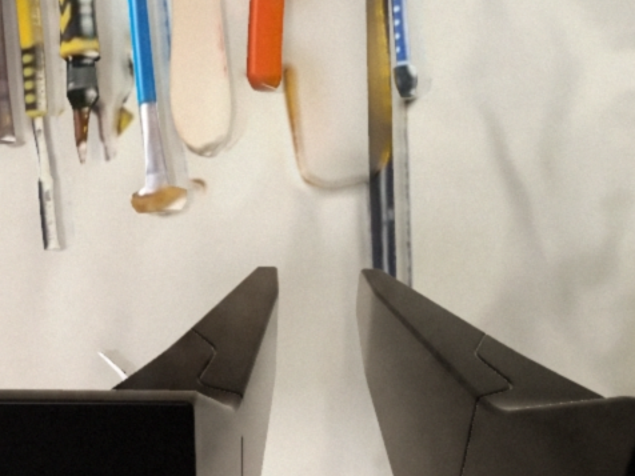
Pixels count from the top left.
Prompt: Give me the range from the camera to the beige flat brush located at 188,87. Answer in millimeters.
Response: 187 millimeters

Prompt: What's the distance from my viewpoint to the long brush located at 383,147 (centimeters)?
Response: 19.2 centimeters

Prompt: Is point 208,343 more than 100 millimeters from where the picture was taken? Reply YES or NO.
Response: NO

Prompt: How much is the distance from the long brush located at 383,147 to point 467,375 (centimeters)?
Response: 13.4 centimeters

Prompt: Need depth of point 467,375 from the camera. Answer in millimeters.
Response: 68 millimeters

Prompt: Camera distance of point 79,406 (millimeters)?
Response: 36 millimeters

